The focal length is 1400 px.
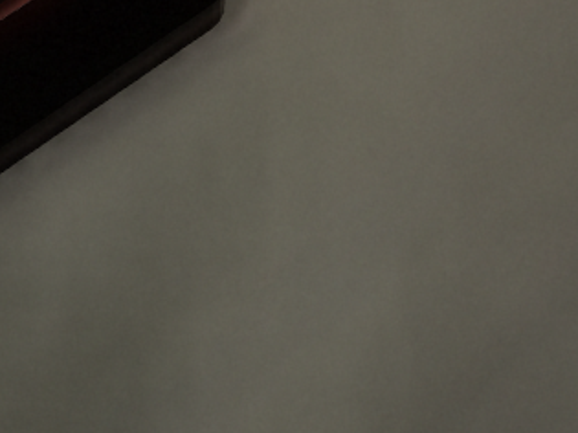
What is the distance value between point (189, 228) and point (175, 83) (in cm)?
2.9

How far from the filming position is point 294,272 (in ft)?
0.768

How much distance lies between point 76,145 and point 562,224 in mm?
84

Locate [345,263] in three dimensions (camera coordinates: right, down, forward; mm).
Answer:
(9, 8, 236)

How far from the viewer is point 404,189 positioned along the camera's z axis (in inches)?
9.56

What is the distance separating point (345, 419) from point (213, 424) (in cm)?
2.1

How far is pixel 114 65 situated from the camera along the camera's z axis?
0.785 ft

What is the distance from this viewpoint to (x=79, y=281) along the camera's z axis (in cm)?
23.0

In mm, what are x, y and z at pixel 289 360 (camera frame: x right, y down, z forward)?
(0, 23, 227)

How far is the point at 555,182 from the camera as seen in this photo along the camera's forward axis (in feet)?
0.806

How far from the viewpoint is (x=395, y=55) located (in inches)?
10.04

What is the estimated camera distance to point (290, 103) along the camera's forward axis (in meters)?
0.249

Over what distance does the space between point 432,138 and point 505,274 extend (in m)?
0.028

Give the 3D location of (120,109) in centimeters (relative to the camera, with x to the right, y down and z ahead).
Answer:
(-3.0, -1.9, 24.5)

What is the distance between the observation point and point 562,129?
0.823 ft

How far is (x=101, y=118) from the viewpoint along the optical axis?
24.4 cm
